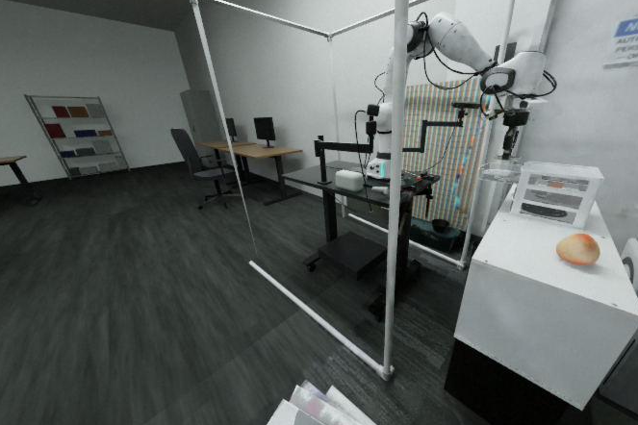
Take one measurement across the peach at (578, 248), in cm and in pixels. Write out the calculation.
Physical span ≈ 7.9 cm
Edge pixels: (578, 232), (578, 265)
Span in pixels = 265 - 232 = 33 px
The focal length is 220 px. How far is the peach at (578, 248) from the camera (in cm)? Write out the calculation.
Depth = focal length * physical span / span in pixels = 220 * 7.9 / 33 = 52.7 cm
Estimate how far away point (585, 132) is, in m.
1.411
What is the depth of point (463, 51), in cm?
84.1
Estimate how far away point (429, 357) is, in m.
1.154
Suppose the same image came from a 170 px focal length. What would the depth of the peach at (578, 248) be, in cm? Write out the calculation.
Depth = focal length * physical span / span in pixels = 170 * 7.9 / 33 = 40.7 cm
